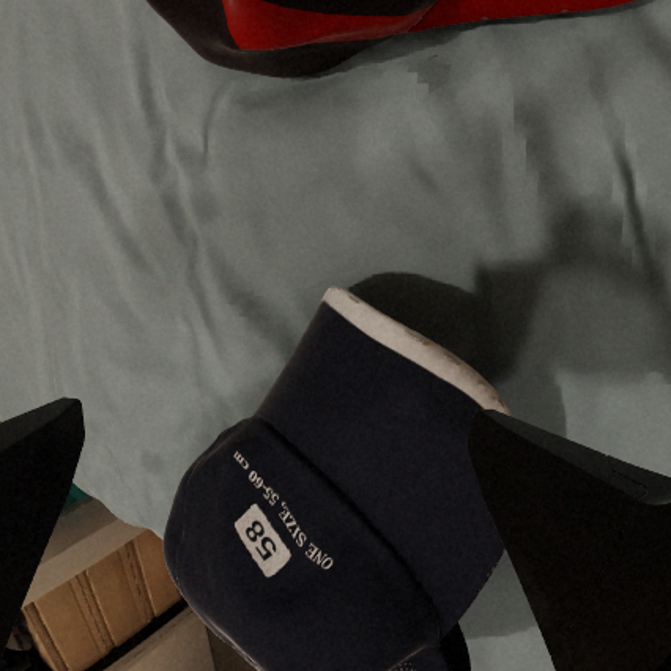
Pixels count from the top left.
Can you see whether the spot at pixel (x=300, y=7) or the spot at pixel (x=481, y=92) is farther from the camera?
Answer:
The spot at pixel (x=481, y=92).
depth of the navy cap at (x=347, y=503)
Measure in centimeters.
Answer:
About 20.0 centimetres.
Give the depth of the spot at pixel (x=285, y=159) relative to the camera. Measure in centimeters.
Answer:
About 24.4 centimetres.
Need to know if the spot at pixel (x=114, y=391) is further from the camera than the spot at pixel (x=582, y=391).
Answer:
Yes.
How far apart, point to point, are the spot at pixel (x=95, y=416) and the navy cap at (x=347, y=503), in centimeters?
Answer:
About 33.2 centimetres.
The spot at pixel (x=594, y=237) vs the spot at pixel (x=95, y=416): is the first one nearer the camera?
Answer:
Yes.
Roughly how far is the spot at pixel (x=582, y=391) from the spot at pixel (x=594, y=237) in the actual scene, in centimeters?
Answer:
About 6.5 centimetres.
